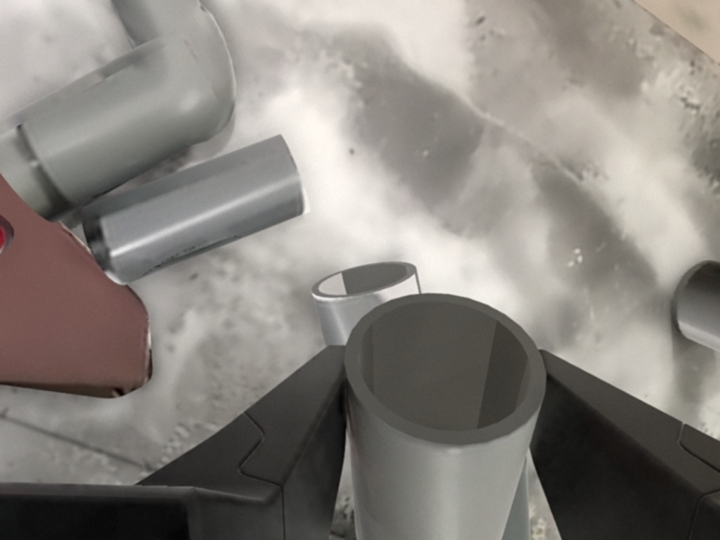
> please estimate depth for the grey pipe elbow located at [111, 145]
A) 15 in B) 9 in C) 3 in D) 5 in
D
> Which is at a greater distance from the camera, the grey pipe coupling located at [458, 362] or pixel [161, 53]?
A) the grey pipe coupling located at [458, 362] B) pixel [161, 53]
B
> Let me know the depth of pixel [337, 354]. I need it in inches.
4 in.
